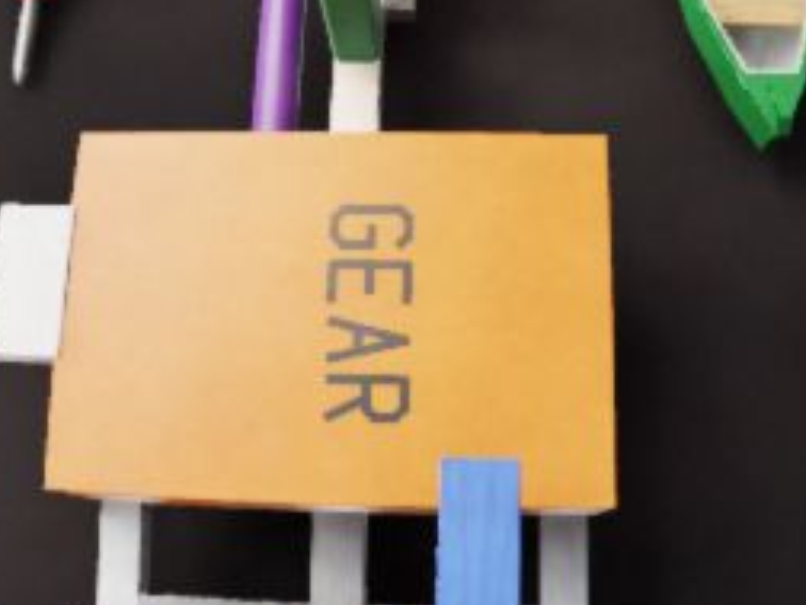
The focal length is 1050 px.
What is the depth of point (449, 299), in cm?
25.0
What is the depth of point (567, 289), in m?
0.251
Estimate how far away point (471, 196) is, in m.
0.257
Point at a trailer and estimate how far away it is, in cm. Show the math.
Location: (327, 350)
Opposite edges: (51, 397), (610, 260)
Span in the image = √((610 − 51)² + (397 − 260)²) = 576 px
Actual span ≈ 14.1 cm
Distance from the camera = focal length × actual span ÷ span in the image = 1050 × 14.1 ÷ 576 = 25.7 cm
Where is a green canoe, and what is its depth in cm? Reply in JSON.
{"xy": [746, 14], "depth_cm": 33.3}
